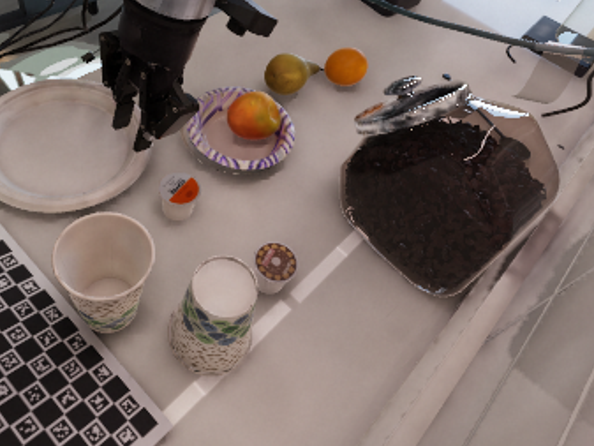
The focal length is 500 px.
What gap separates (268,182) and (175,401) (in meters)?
0.295

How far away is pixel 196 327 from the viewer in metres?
0.456

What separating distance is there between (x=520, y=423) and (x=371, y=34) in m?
0.767

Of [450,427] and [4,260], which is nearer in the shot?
[450,427]

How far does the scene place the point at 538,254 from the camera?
0.574m

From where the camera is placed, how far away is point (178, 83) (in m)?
0.467

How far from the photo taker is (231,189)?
645 mm

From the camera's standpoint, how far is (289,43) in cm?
84.4

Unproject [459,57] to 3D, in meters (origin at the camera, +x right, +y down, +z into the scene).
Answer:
(0.288, -0.305, 0.935)

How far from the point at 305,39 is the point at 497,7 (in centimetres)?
46.8

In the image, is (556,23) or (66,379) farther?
(556,23)

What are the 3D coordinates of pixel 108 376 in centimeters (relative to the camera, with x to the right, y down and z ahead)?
(-18.2, 14.5, 47.7)

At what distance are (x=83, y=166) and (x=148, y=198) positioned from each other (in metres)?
0.094

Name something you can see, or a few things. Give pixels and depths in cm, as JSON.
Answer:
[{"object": "paper cup", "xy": [90, 274], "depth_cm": 50.8}, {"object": "small cup", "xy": [281, 263], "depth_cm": 55.4}, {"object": "dark jar", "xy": [390, 184], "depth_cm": 57.8}]

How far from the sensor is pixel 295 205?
658mm

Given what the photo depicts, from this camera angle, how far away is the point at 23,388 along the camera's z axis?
0.432 meters

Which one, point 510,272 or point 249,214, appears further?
point 249,214

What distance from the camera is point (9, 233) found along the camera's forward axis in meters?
0.533
